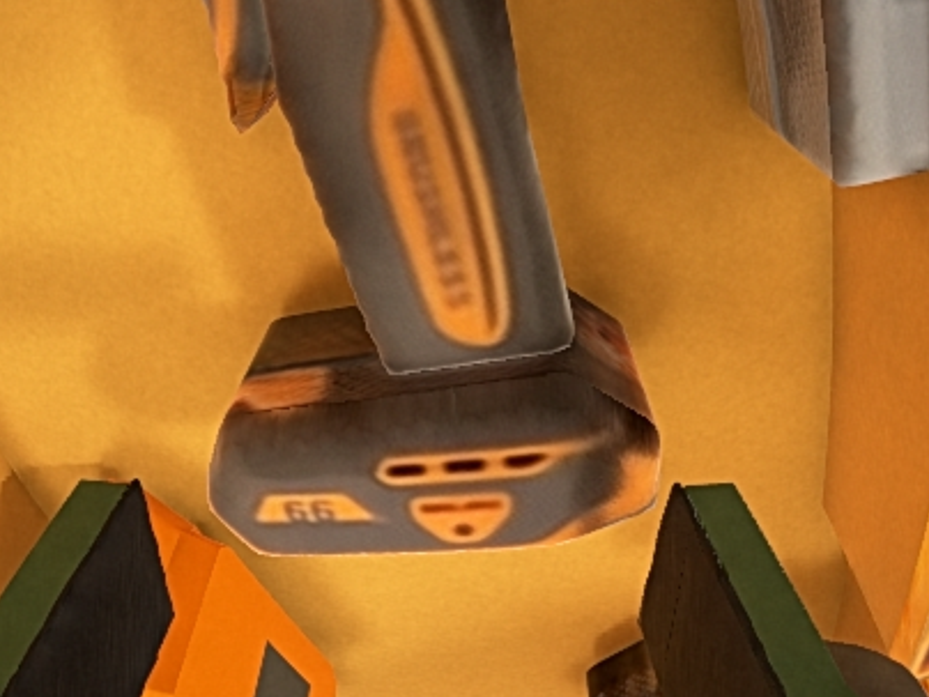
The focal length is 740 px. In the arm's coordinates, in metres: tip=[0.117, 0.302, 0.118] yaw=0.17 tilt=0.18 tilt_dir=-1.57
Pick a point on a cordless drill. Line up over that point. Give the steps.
Cordless drill: at (428, 143)
Where the gripper would land: (424, 335)
Gap right in the image ≈ 0.001 m
Gap up in the image ≈ 0.037 m
Image right, in the arm's axes = (cos(yaw), sin(yaw)) = (cos(0.17), sin(0.17)) = (0.986, 0.169)
Image up, in the arm's axes = (-sin(yaw), cos(yaw)) = (-0.169, 0.986)
Move = gap right × image right + gap up × image up = 0.001 × (0.986, 0.169) + 0.037 × (-0.169, 0.986) = (-0.005, 0.037) m
New position = tip + move = (0.117, 0.302) + (-0.005, 0.037) = (0.112, 0.339) m
Distance to move = √((-0.005)² + 0.037²) = 0.037 m
Lined up before moving (within 0.02 m)? 0.037 ≥ 0.02, so no
